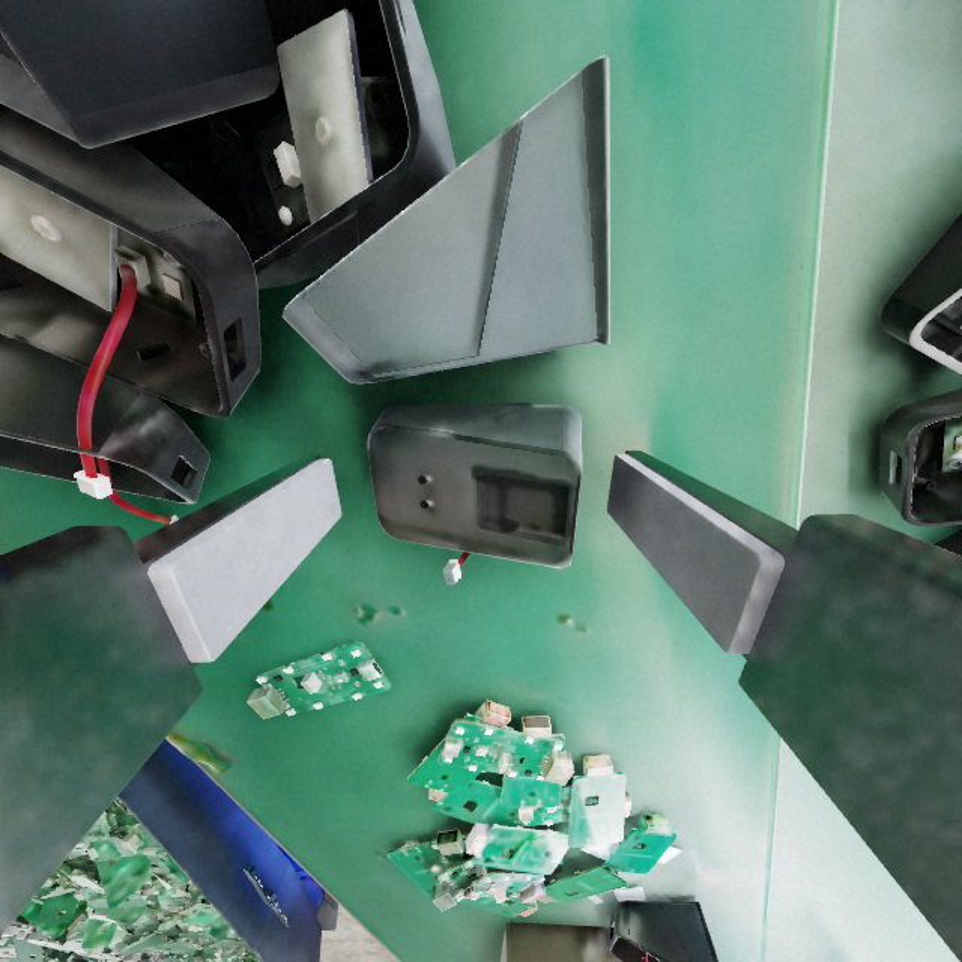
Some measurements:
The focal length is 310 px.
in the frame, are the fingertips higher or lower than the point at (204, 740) In the frame, the fingertips appear higher than the point at (204, 740).
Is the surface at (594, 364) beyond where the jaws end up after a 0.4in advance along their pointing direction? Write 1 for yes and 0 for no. 1
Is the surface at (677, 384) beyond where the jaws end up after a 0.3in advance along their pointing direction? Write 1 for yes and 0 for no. 1
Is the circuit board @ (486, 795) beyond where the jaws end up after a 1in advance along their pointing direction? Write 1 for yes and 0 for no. 0
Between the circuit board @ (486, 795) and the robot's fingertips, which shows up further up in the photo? The robot's fingertips are further up in the photo.
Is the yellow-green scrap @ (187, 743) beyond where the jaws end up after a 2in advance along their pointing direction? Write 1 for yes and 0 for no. 0
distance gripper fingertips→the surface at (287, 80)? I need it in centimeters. Approximately 9.3cm.
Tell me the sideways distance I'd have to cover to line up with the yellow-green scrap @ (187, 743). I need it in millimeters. 145mm left, roughly.
